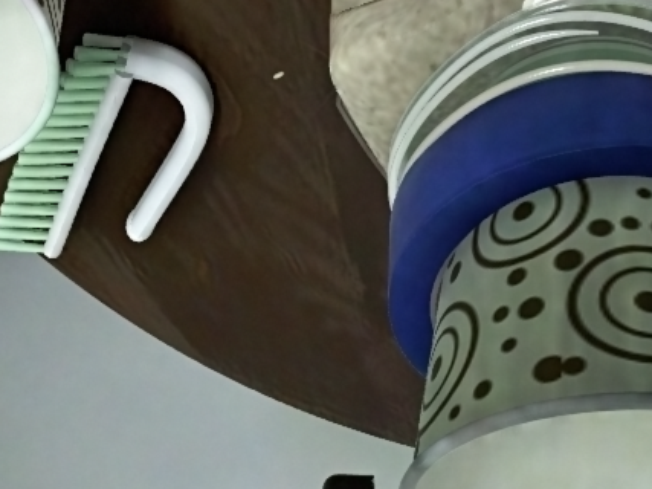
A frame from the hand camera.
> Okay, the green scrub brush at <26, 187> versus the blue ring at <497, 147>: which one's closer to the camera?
blue ring
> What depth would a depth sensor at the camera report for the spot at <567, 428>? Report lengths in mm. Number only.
265
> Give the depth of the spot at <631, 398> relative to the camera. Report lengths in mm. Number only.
180
